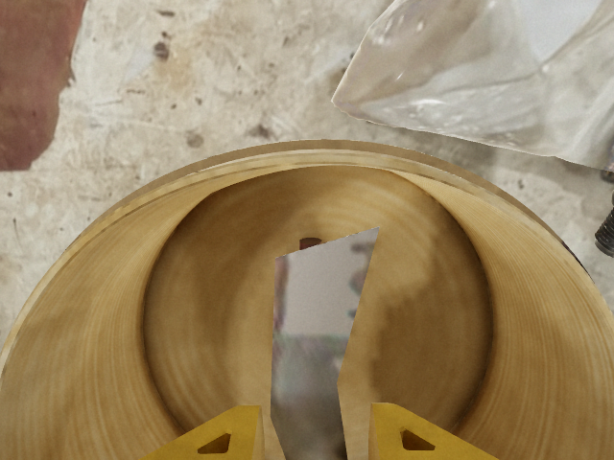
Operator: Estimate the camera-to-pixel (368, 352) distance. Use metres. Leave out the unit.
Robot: 0.232
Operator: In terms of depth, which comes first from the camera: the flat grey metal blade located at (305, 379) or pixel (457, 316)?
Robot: flat grey metal blade located at (305, 379)
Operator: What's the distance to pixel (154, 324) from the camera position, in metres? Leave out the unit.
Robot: 0.231
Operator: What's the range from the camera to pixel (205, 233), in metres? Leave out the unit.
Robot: 0.224
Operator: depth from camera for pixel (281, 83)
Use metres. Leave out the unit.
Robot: 0.221
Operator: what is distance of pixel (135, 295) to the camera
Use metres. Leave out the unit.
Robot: 0.216
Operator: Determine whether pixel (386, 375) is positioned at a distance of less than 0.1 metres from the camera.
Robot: no
